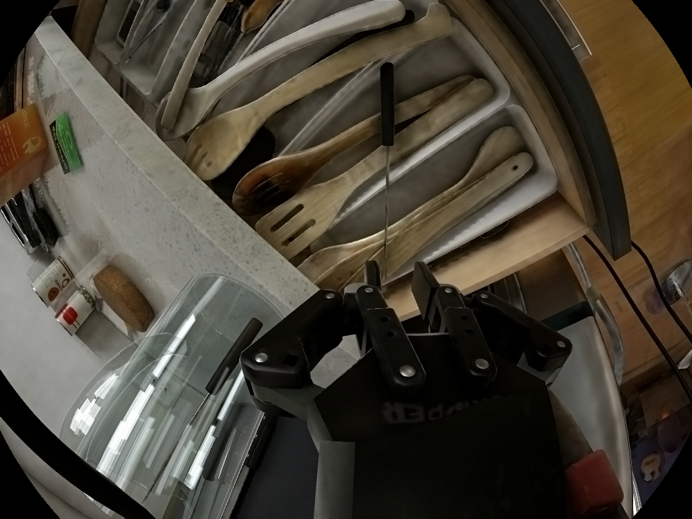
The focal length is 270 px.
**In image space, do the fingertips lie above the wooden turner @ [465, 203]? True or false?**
False

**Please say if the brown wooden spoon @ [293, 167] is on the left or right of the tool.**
left

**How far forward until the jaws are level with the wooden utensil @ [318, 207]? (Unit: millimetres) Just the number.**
124

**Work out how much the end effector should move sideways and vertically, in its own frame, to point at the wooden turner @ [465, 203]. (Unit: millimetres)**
right 87, up 33

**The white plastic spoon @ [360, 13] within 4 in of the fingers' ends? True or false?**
False

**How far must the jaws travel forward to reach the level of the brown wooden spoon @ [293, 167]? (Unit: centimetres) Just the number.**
11.1

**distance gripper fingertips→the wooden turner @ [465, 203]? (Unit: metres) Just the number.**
0.132

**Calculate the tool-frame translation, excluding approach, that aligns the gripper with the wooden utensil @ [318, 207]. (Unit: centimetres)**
left 6.2, up 1.9

